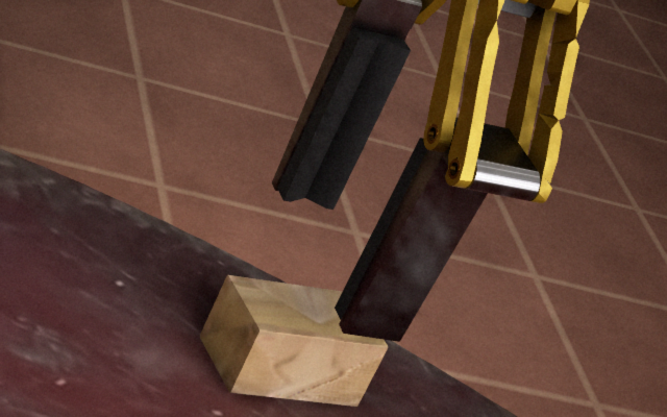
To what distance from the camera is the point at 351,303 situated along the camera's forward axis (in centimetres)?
55.0

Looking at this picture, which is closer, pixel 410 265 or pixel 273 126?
pixel 410 265

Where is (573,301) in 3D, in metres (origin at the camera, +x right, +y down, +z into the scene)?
(0.343, 0.133, 2.489)

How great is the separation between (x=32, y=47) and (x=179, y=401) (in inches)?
76.93

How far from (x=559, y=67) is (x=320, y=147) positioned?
0.382ft

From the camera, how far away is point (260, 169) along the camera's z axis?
8.019 ft

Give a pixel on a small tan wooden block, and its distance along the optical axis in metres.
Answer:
(272, 322), 0.589 metres

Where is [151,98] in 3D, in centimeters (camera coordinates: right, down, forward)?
(-26.0, -15.7, 249.1)

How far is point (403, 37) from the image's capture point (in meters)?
0.591

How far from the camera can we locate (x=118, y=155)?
91.32 inches

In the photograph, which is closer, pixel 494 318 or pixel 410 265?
pixel 410 265

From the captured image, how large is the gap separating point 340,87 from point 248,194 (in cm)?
179.1

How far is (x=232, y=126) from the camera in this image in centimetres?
251.8

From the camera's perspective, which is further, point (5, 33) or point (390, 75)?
point (5, 33)

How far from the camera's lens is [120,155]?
232.2cm

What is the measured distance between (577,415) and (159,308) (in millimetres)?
1674

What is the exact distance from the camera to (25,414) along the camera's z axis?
0.545 metres

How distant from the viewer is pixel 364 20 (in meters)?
0.582
